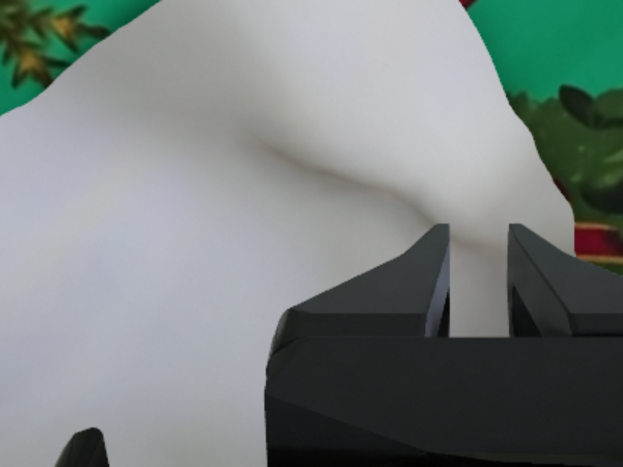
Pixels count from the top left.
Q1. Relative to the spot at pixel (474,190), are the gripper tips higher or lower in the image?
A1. lower

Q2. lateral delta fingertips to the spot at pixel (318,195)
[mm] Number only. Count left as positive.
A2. 41

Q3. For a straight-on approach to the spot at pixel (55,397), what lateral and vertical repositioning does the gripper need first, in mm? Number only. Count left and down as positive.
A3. (122, 85)

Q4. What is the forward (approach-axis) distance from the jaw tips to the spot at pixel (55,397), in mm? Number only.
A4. 54

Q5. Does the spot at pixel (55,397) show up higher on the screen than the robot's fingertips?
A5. no

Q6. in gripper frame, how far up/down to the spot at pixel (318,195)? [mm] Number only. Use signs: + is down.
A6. 19

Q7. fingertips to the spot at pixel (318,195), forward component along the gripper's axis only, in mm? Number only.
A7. 58

